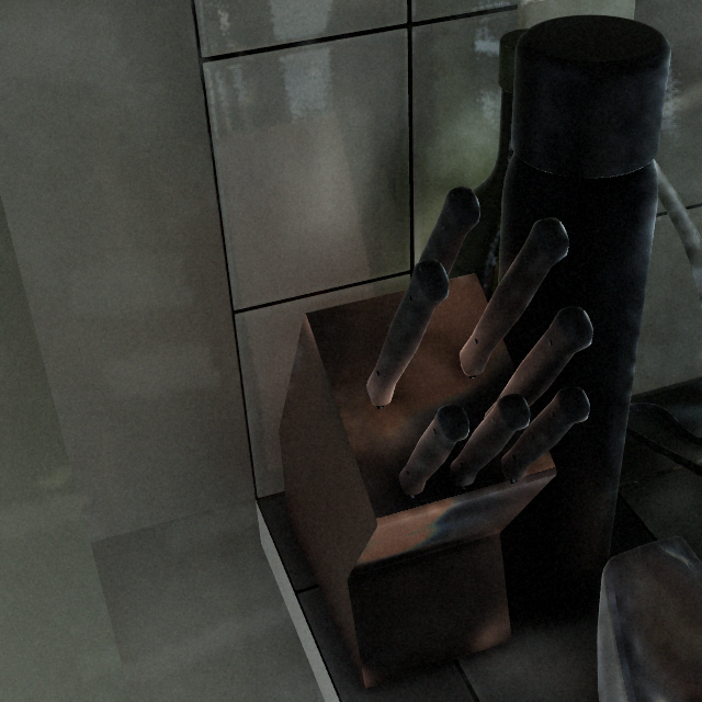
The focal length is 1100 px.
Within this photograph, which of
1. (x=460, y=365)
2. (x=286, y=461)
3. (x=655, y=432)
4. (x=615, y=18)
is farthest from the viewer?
(x=655, y=432)

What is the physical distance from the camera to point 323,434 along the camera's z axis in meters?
0.55

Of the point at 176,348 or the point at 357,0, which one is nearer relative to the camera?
the point at 357,0

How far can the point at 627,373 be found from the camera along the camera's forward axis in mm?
550

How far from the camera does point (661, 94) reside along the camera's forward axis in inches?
18.43

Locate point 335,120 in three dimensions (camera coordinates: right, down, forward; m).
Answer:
(-0.009, -0.125, 0.596)

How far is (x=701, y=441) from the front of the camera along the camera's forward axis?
2.468 ft

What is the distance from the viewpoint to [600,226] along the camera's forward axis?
48.6cm

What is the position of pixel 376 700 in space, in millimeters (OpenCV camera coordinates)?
(14, 191, 601)

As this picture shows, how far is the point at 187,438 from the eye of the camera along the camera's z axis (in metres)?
0.69

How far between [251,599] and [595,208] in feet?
1.41

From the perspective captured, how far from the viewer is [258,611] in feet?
2.62

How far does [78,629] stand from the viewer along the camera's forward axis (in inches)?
30.70

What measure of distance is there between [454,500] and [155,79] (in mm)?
257

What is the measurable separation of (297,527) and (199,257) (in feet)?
0.61

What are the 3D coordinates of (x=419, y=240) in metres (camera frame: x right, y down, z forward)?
(0.041, -0.066, 0.659)

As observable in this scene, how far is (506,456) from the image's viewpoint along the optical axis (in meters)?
0.49

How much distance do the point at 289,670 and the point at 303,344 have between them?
390 millimetres

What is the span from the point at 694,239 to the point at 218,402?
30.4cm

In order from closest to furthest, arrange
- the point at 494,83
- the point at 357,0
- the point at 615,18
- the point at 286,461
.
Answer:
the point at 615,18
the point at 357,0
the point at 494,83
the point at 286,461

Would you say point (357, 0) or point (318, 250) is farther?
point (318, 250)

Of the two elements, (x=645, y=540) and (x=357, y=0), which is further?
(x=645, y=540)

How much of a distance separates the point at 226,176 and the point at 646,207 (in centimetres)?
22.5
